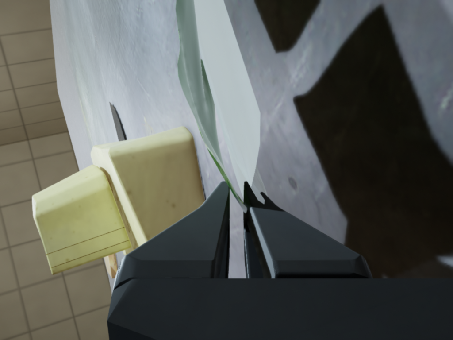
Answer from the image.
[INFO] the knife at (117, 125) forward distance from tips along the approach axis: 0.390 metres
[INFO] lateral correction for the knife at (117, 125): left
